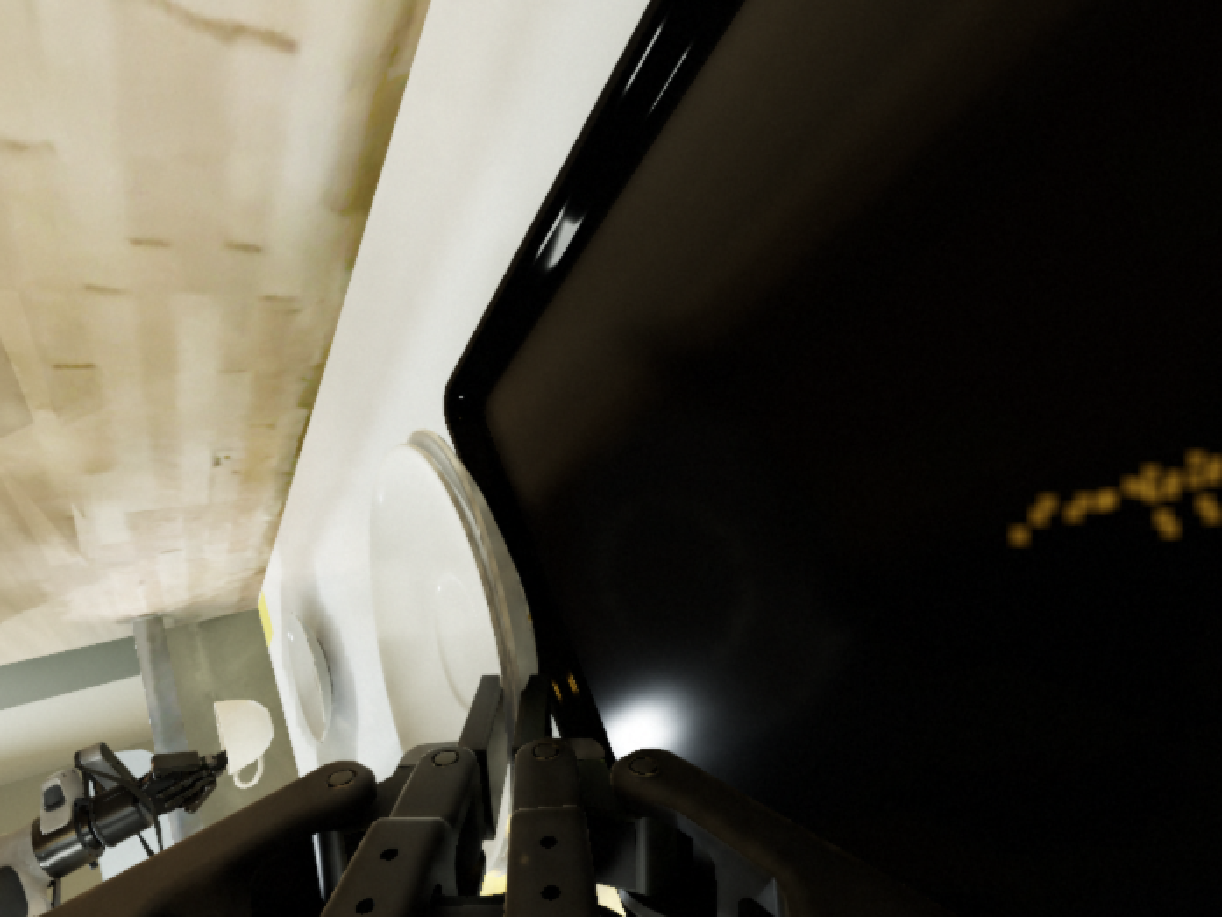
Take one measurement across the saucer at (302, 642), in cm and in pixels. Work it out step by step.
True size ~ 14.3 cm
Edges: (296, 615), (326, 732)
Apparent size = sqrt((326 - 296)**2 + (732 - 615)**2) = 121 px
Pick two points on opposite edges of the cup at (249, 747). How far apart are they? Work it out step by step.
True size ~ 12.5 cm
Edges: (239, 699), (256, 781)
Apparent size = sqrt((256 - 239)**2 + (781 - 699)**2) = 84 px
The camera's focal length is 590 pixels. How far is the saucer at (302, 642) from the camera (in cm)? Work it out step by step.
Distance from the camera = focal length * true size / apparent size = 590 * 14.3 / 121 = 69.7 cm
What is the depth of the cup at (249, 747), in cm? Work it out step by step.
Distance from the camera = focal length * true size / apparent size = 590 * 12.5 / 84 = 87.8 cm
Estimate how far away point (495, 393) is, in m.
0.283
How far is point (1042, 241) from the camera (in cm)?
11.2
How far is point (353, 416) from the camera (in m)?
0.468
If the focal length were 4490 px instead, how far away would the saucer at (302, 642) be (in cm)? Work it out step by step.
Distance from the camera = focal length * true size / apparent size = 4490 * 14.3 / 121 = 530.6 cm
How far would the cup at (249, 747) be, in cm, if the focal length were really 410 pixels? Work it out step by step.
Distance from the camera = focal length * true size / apparent size = 410 * 12.5 / 84 = 61.0 cm
